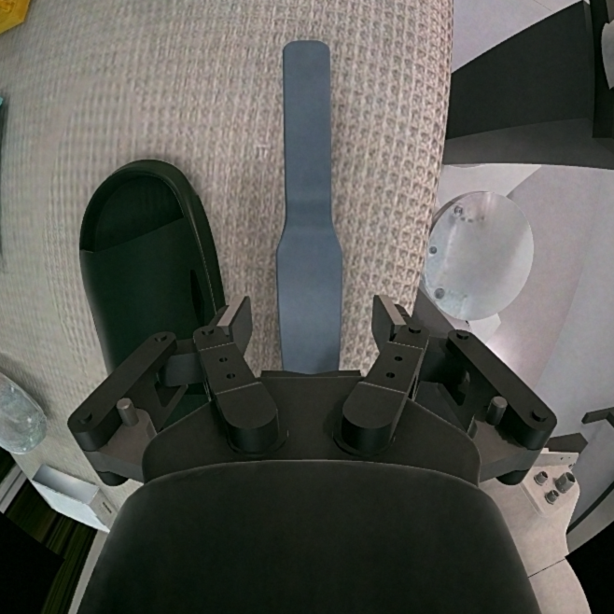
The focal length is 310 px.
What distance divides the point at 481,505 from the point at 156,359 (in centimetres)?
10.0

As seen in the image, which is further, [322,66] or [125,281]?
[125,281]

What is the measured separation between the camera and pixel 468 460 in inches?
2.26

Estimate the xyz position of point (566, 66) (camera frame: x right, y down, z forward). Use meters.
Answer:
(0.245, -0.224, 0.150)

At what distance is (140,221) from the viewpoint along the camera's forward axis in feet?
0.604

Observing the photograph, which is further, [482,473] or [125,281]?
[125,281]

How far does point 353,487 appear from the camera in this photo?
0.094ft

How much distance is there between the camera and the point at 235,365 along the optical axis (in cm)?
8.6

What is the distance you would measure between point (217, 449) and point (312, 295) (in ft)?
0.403

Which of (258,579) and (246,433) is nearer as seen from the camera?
(258,579)

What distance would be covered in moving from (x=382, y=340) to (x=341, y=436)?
0.076 meters

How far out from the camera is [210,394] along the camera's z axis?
0.096 m

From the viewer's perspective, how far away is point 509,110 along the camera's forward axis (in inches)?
10.08

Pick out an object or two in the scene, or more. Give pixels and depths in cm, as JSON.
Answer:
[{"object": "white box", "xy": [91, 507], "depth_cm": 30.8}, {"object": "blue-grey brush", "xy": [306, 344], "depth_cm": 19.1}]

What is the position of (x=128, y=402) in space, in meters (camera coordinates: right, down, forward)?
(-0.051, 0.028, 0.075)

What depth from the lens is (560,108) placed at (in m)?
0.175

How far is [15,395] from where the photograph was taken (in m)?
0.223
